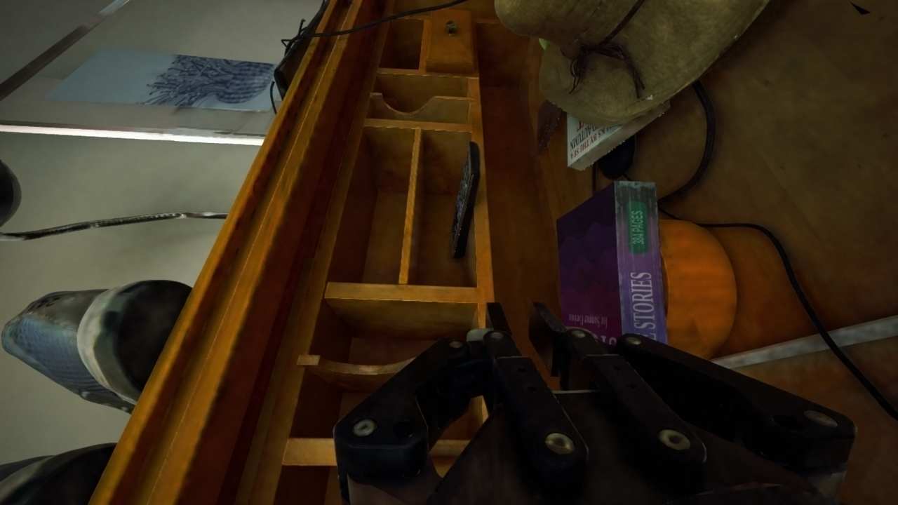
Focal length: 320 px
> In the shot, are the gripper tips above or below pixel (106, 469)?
above
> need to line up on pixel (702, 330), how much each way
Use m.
right: 0.138 metres and down: 0.025 metres
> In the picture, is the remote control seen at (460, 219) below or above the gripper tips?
above
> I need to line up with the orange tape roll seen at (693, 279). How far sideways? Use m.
right: 0.130 metres
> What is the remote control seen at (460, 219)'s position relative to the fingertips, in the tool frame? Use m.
left: 0.013 metres, up: 0.027 metres and forward: 0.249 metres
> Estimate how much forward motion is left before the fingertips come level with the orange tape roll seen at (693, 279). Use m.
0.040 metres
